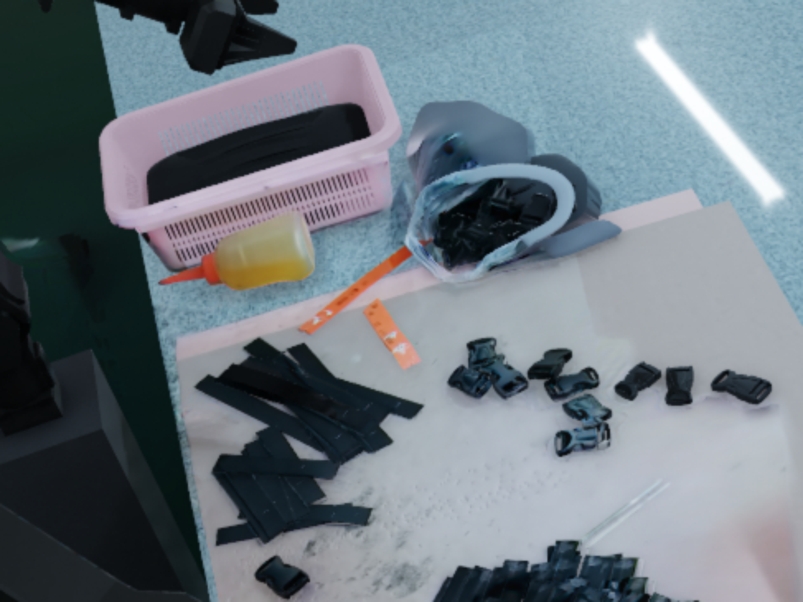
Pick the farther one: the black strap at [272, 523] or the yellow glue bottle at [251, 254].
The yellow glue bottle

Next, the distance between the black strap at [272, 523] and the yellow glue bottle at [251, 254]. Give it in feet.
1 foot

